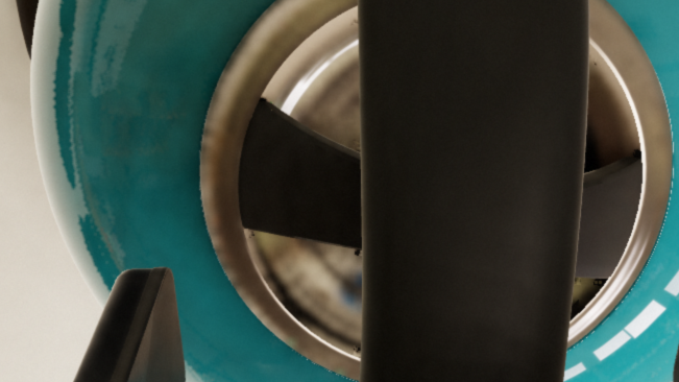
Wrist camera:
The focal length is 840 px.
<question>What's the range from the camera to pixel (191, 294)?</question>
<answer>182 mm</answer>
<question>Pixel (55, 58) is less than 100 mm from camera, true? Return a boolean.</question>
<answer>False</answer>
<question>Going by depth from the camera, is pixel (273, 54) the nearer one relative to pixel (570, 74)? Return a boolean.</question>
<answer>False</answer>
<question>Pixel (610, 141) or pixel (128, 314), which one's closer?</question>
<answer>Pixel (128, 314)</answer>
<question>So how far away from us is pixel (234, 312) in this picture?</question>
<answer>179 mm</answer>
